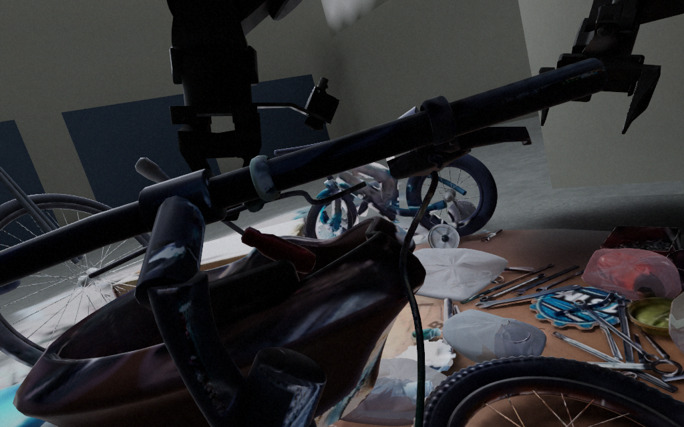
Determine whether the red handled screwdriver @ x=298, y=255 or the black bicycle wheel @ x=638, y=404 is closer to the camera.
the red handled screwdriver
Tell me how far into the scene the spot at x=254, y=269 sits, measured from the camera. (Unit: cm) No need to be exact.
~27 centimetres
Camera distance of the translucent plastic bag @ x=447, y=281 (cm)? No need to be exact.
~118 centimetres
Depth to the spot at x=663, y=65, please. (Unit: cm) No need to be exact.
~158 centimetres
Measure how much further back the spot at x=185, y=405 is relative to the spot at x=447, y=111. (Unit: cm) No need to be exact.
~5 centimetres
